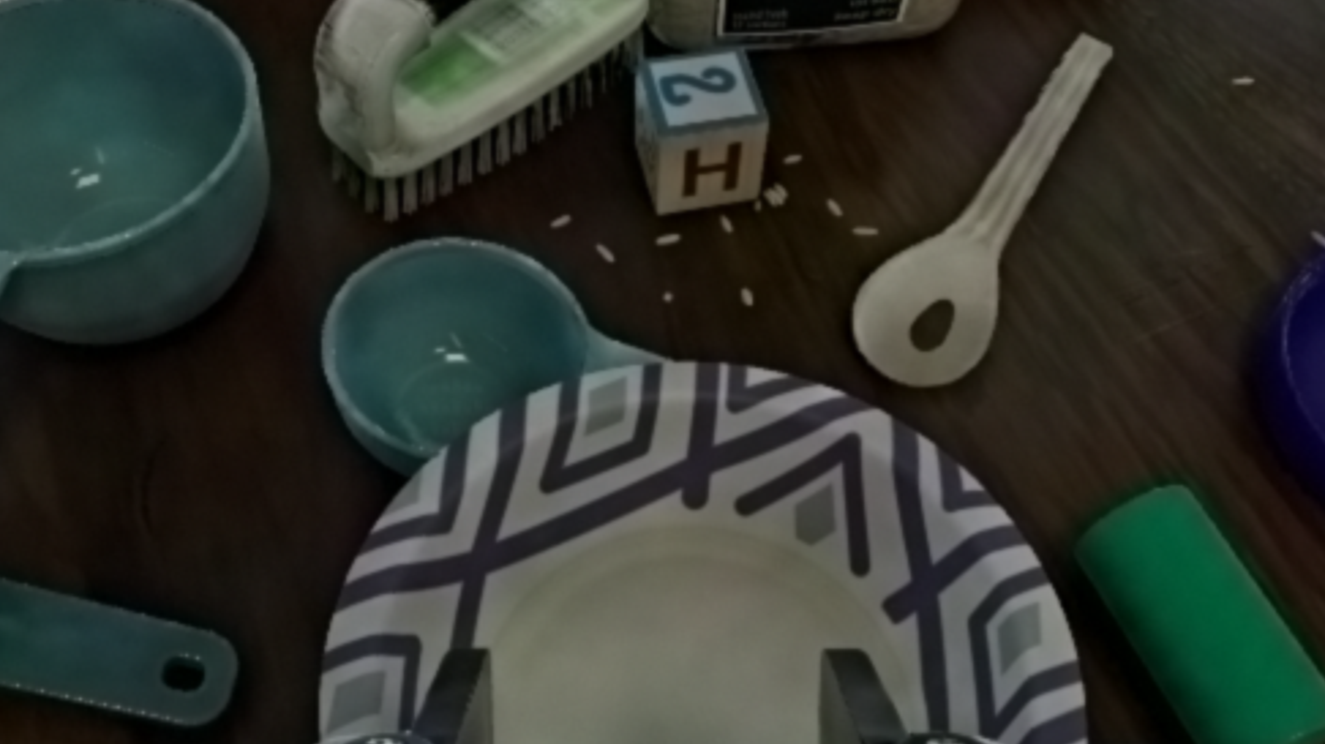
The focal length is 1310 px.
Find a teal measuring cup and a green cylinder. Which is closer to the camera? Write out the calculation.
Teal measuring cup: pixel (39, 132), depth ≈ 35.3 cm
Green cylinder: pixel (1200, 660), depth ≈ 27.4 cm
Comparison: 27.4 < 35.3
Closer to the camera: green cylinder
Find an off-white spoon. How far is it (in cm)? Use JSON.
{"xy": [1010, 181], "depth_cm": 37.3}
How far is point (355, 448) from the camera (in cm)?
32.8
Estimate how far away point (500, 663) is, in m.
0.296
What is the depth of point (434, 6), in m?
0.325
